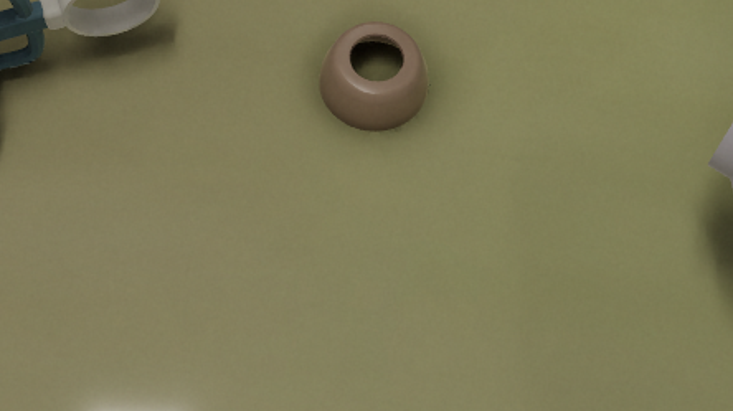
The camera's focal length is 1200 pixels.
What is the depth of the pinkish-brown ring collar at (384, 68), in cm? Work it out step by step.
True span ≈ 3.7 cm
Edges: (336, 117), (413, 39)
Apparent span = √((413 − 336)² + (117 − 39)²) = 110 px
Distance = focal length × true span ÷ apparent span = 1200 × 3.7 ÷ 110 = 40.4 cm
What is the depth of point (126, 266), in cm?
37.4
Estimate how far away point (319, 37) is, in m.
0.42
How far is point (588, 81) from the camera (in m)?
0.42
